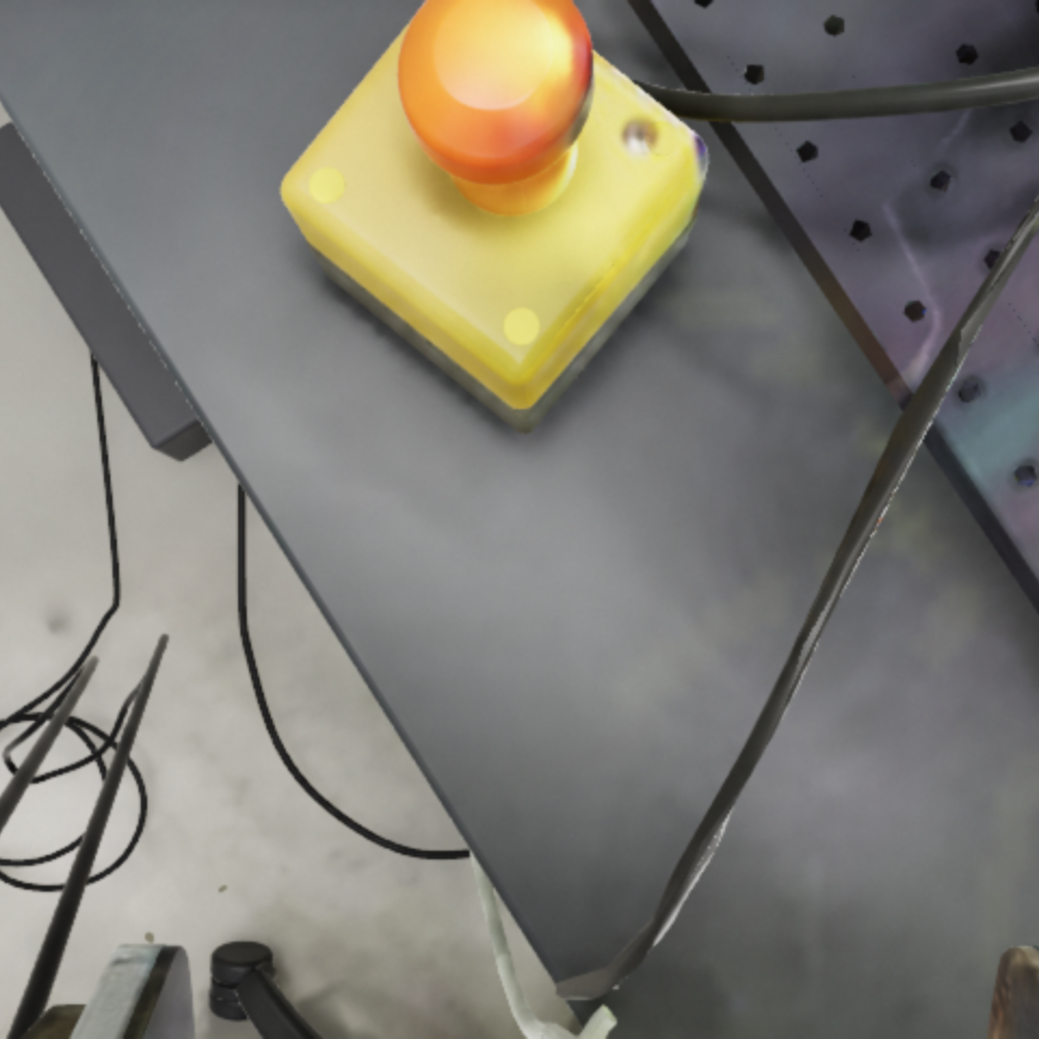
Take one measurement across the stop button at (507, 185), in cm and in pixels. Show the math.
True size ≈ 8.5 cm
Opposite edges: (368, 72), (642, 296)
Size in the image = √((642 − 368)² + (296 − 72)²) = 354 px
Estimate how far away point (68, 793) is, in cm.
105.8
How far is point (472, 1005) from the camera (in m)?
1.04
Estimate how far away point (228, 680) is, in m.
1.07
